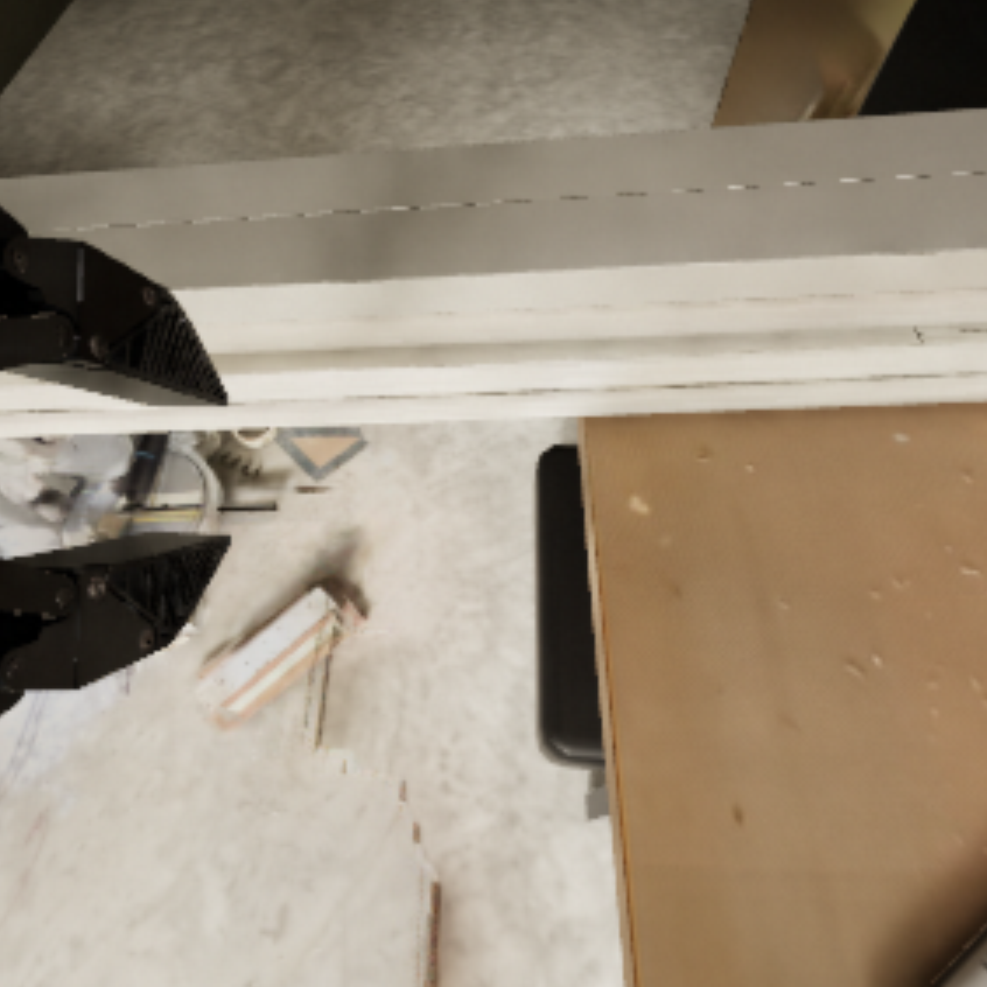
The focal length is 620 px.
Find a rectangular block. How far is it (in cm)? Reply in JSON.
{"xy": [264, 677], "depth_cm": 118.0}
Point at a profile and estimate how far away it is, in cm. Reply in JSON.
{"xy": [817, 152], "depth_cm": 27.1}
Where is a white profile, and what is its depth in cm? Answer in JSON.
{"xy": [218, 418], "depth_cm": 31.8}
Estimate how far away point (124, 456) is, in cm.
116.7
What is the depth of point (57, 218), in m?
0.298
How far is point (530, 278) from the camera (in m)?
0.252
